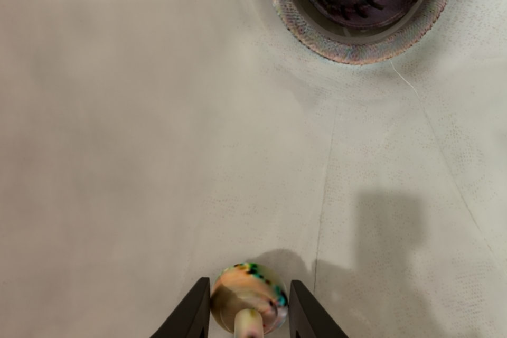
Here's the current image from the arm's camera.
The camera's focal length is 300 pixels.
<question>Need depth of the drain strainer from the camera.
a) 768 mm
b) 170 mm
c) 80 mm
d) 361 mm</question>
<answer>b</answer>
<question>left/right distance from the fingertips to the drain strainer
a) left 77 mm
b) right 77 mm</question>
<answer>b</answer>
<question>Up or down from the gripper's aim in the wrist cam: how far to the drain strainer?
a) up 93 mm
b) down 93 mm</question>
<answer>a</answer>
